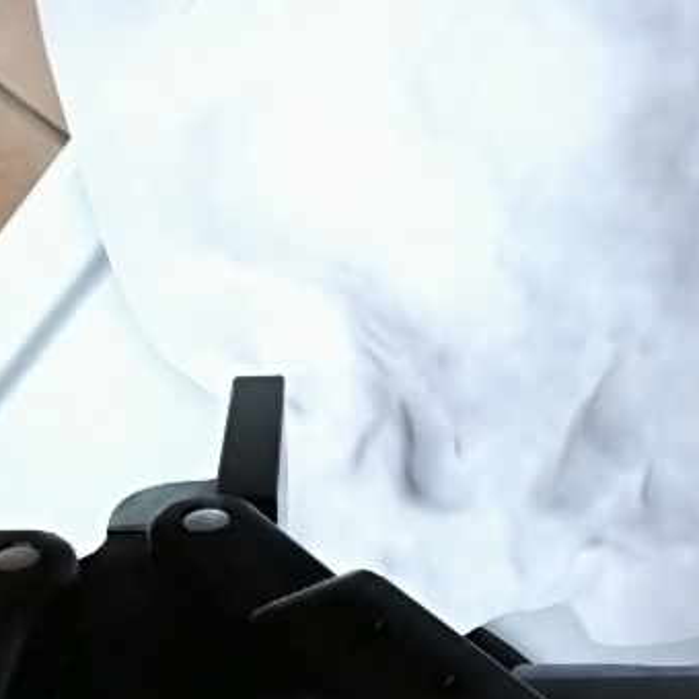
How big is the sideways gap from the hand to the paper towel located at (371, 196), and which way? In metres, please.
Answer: left 0.020
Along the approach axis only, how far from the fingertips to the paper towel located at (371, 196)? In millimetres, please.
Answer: 101
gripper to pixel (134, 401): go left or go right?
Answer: left
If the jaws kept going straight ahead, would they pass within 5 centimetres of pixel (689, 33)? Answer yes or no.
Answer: No
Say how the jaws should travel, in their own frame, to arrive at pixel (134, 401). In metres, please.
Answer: left 0.078, down 0.049, forward 0.107
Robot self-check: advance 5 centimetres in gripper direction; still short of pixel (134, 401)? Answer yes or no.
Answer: Yes
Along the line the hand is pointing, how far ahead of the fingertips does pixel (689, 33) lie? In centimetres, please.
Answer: 9.1
